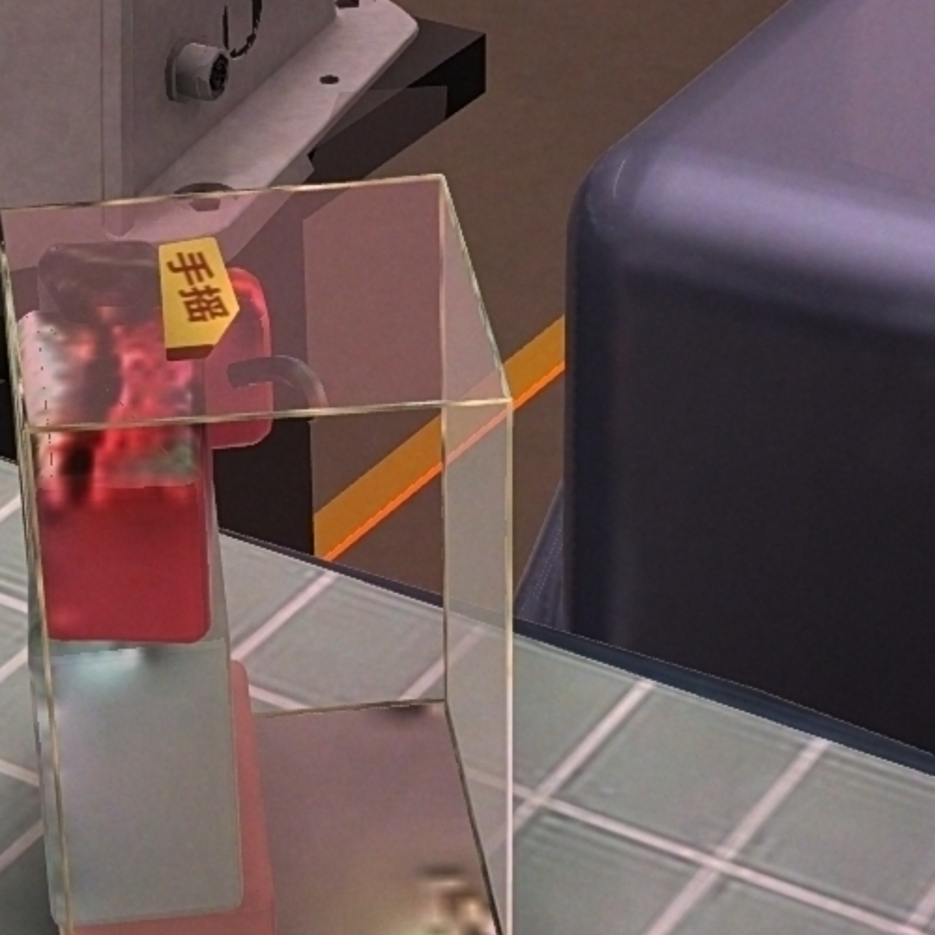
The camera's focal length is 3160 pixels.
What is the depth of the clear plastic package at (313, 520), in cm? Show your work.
True size ≈ 8.1 cm
Edge pixels: (24, 542), (511, 506)
Apparent size = √((511 − 24)² + (542 − 506)²) = 488 px
Depth = focal length × true size ÷ apparent size = 3160 × 8.1 ÷ 488 = 52.5 cm
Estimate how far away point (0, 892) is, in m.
0.60
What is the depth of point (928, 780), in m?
0.62
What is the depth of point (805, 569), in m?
0.81
